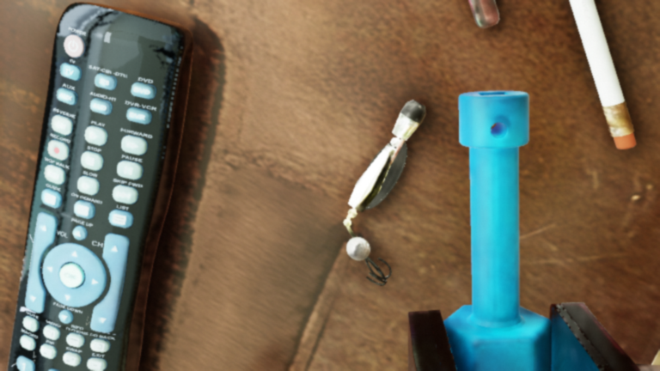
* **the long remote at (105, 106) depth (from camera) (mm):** 273
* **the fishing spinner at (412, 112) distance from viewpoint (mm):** 275
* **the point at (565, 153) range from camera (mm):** 278
